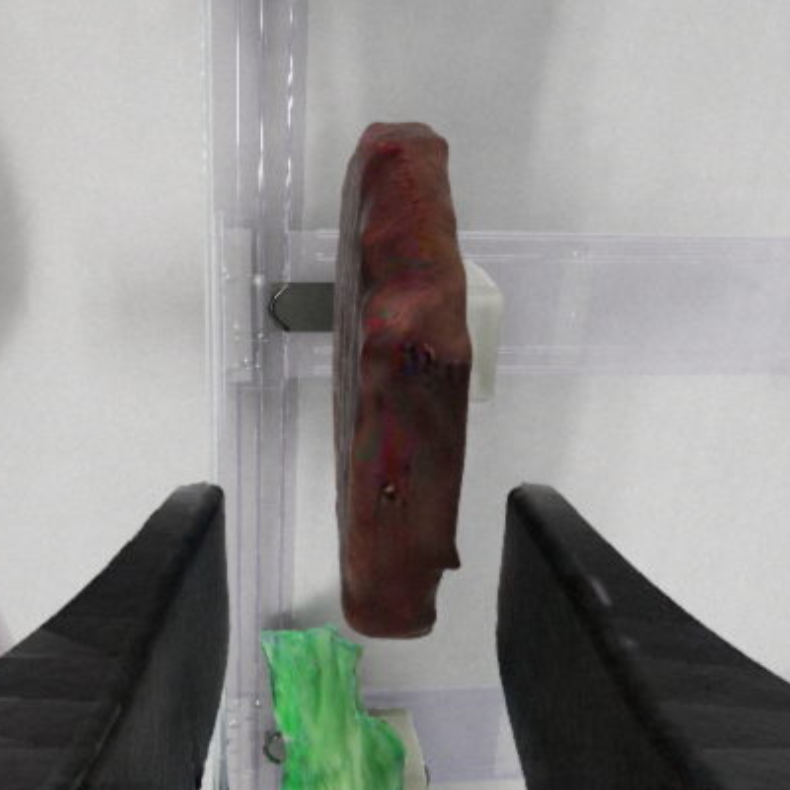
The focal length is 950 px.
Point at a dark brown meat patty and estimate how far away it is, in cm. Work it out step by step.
Location: (397, 186)
Endpoints: (401, 122), (401, 639)
Size in the image = 639 - 122 = 517 px
Actual size ≈ 8.2 cm
Distance from the camera = focal length · actual size / size in the image = 950 · 8.2 / 517 = 15.1 cm
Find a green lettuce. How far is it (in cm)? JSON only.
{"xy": [316, 684], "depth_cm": 23.9}
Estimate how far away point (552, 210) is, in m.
0.216
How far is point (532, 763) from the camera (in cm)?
10.6
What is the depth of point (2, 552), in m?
0.239
